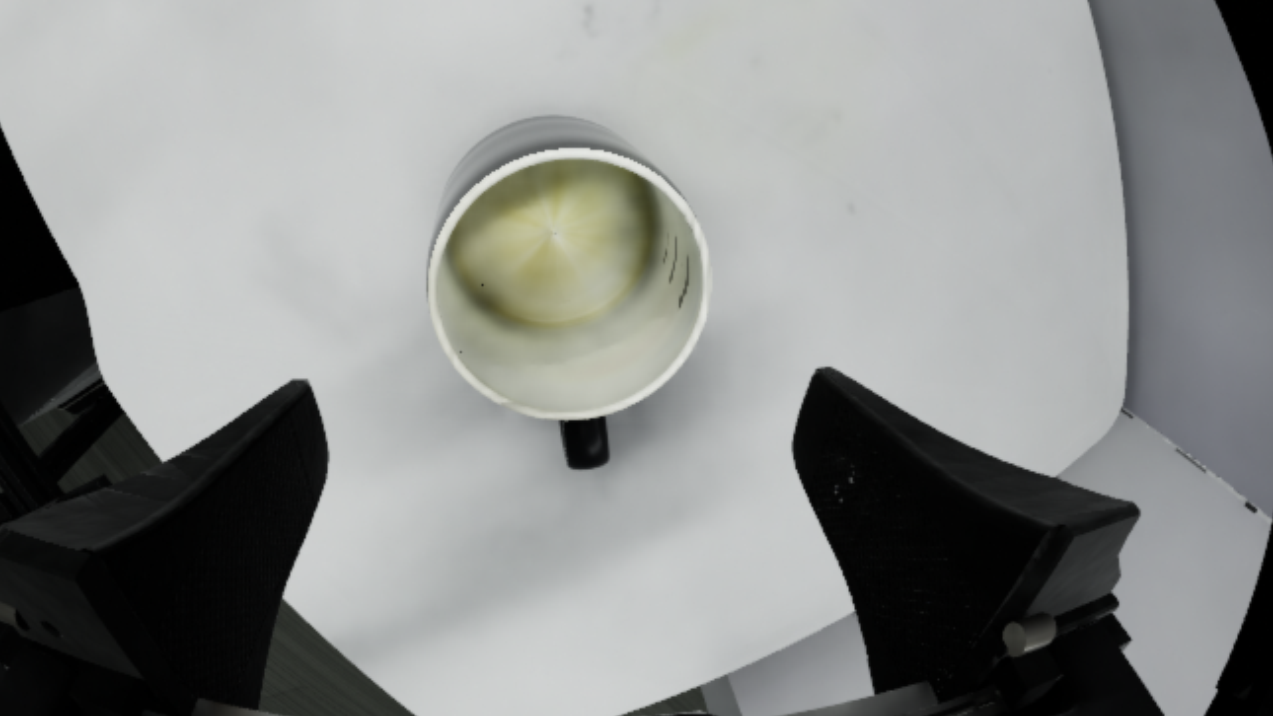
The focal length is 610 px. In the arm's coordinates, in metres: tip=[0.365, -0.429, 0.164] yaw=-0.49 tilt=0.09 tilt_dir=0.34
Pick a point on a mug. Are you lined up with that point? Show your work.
Mug: pixel (595, 273)
Spot straight below the gripper: (531, 249)
Offset right in the picture ≈ 0.027 m
Offset up in the picture ≈ -0.010 m
Picture right, in the arm's axes = (cos(yaw), sin(yaw)) = (cos(-0.49), sin(-0.49)) = (0.882, -0.471)
Picture up, in the arm's axes = (-sin(yaw), cos(yaw)) = (0.471, 0.882)
Move = offset right × picture right + offset up × picture up = 0.027 × (0.882, -0.471) + (-0.010) × (0.471, 0.882) = (0.019, -0.022) m
Target = tip + move = (0.365, -0.429) + (0.019, -0.022) = (0.384, -0.451) m
Length of the move = √(0.019² + (-0.022)²) = 0.029 m
Lined up (within 0.02 m)? 0.029 ≥ 0.02, so no
